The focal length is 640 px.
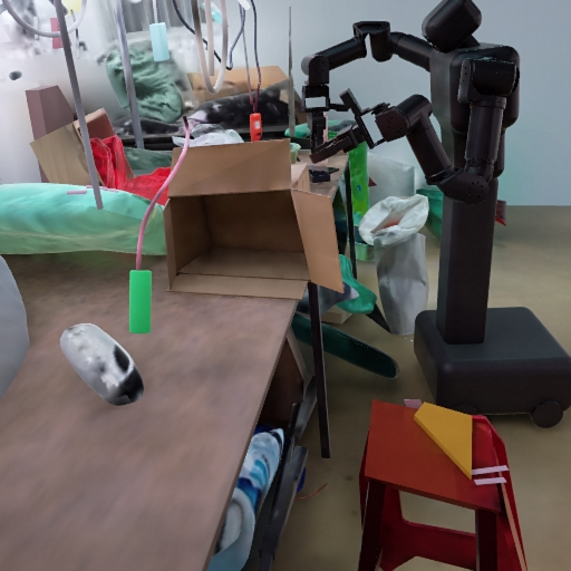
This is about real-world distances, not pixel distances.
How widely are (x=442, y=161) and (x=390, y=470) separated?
2.924ft

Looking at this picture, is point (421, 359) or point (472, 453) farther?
point (421, 359)

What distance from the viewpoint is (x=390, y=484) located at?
3.697 ft

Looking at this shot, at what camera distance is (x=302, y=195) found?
4.566 ft

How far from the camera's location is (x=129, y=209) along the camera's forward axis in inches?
57.01

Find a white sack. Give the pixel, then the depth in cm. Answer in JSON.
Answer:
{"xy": [393, 236], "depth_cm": 263.6}

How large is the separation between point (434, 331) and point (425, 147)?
815 mm

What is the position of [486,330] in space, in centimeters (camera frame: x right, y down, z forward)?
(71.6, 16.1, 227.4)

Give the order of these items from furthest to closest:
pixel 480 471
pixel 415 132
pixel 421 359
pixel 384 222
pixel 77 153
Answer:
pixel 384 222, pixel 421 359, pixel 77 153, pixel 415 132, pixel 480 471

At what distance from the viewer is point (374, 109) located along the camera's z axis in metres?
1.75

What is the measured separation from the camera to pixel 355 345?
2.31 metres

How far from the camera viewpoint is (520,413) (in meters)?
2.13

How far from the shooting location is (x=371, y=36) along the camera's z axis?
2.27m

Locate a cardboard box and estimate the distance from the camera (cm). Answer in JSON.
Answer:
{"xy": [262, 248], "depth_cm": 169.3}

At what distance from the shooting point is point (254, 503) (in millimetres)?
1674

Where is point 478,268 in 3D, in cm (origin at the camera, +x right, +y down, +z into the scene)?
(63.0, -5.6, 208.0)

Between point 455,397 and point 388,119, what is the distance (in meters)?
0.95

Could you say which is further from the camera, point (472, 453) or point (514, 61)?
point (514, 61)

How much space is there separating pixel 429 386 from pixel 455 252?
1.603ft
